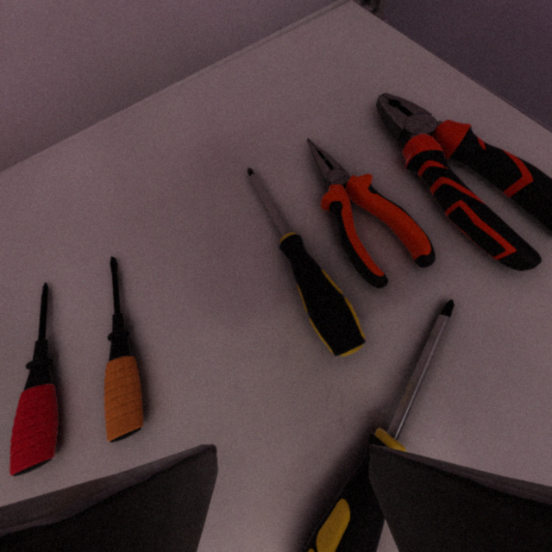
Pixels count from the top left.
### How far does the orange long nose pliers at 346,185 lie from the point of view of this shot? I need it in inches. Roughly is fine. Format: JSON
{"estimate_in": 7}

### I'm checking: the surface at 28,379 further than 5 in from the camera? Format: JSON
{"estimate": true}

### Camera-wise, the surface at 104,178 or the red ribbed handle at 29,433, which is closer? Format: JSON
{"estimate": "red ribbed handle at 29,433"}

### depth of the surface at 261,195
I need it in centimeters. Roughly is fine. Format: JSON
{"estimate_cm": 20}

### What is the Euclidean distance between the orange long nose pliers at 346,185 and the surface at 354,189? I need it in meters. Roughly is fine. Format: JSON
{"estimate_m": 0.01}

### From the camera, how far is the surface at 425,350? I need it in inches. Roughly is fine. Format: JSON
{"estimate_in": 5}

